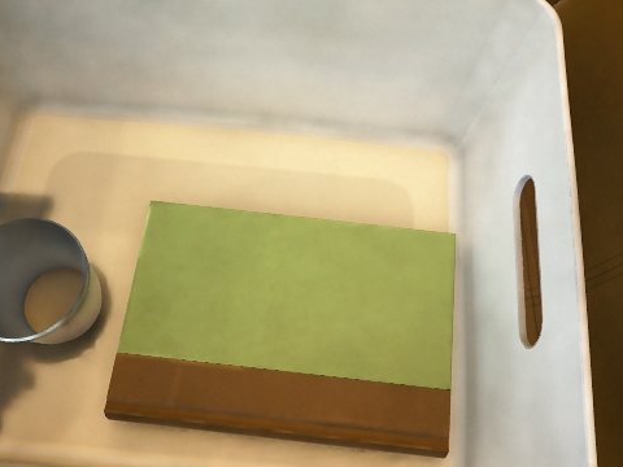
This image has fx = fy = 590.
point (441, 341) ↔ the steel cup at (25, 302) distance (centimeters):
29.1
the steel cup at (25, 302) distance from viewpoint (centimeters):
42.0
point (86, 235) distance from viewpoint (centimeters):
44.4
